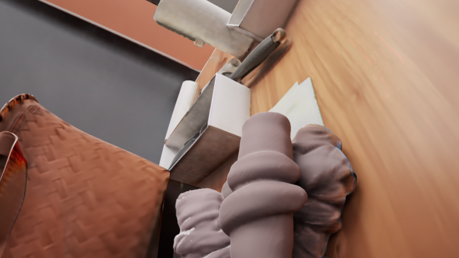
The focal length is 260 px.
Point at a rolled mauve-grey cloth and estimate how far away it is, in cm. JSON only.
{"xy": [262, 156], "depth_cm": 12.1}
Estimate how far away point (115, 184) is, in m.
0.19
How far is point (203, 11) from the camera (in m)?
0.39
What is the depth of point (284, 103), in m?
0.26
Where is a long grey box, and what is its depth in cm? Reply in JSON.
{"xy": [263, 3], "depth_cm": 32.7}
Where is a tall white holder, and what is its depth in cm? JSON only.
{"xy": [191, 26], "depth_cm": 39.3}
